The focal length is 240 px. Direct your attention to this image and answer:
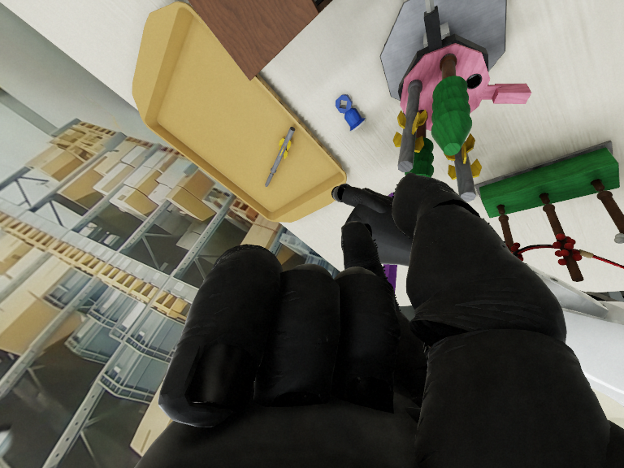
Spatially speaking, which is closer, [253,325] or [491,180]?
[253,325]

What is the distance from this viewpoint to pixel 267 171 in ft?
1.84

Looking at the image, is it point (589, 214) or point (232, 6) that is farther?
point (589, 214)

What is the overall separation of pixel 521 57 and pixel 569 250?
0.25 metres

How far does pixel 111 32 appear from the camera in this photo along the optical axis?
0.41m

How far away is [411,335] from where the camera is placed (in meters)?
0.10

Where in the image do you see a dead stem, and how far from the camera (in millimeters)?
[467,184], 180 millimeters

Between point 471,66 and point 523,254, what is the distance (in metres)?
0.52

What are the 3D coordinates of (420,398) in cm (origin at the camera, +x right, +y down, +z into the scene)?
(3.4, 5.1, 7.5)

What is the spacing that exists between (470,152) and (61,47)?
30.92 inches

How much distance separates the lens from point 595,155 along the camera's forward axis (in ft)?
1.13

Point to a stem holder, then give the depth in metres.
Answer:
(577,174), 0.346 metres

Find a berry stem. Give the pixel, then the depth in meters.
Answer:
(509, 236), 0.376 meters

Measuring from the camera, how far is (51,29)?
17.29 inches

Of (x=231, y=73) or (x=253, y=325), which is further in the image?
(x=231, y=73)

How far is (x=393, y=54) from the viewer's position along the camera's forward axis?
12.57 inches

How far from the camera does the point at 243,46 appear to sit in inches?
11.86

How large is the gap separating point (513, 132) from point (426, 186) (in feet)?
1.36

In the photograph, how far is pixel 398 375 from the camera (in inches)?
3.39

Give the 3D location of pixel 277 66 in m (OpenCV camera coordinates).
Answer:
(-0.055, -0.268, 0.383)
